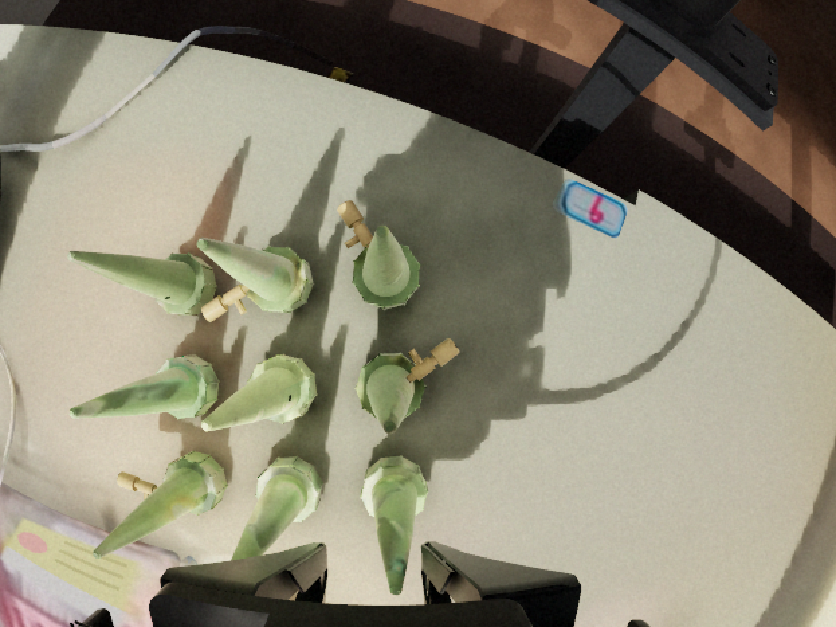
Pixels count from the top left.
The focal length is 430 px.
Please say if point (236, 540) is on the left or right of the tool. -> left
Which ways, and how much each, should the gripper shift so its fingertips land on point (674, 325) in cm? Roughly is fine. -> 17 cm right, then 9 cm up, then 6 cm forward
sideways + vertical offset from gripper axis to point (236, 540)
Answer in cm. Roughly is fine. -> 8 cm left, then 3 cm down
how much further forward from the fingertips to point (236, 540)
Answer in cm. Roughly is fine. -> 7 cm
